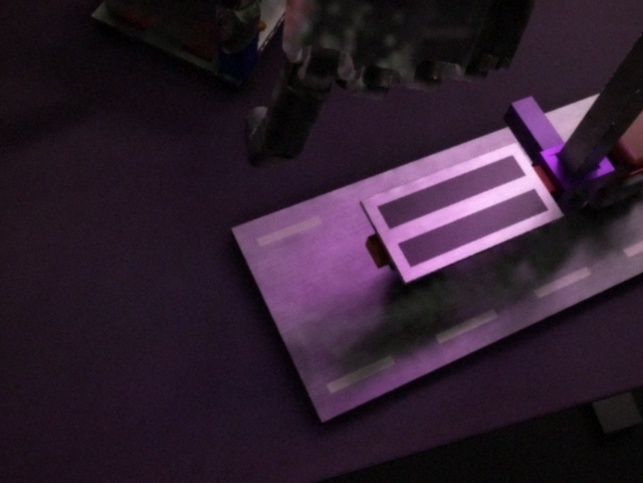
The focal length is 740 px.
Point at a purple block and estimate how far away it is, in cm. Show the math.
Position in the image: (524, 113)
Opposite edges: (516, 137), (546, 117)
Size in pixels = √((546 − 516)² + (137 − 117)²) = 36 px
Actual size ≈ 1.9 cm
Distance from the camera = focal length × actual size ÷ size in pixels = 740 × 1.9 ÷ 36 = 39.1 cm
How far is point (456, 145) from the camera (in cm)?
44.6
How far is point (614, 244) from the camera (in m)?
0.42
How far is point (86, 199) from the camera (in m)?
0.40
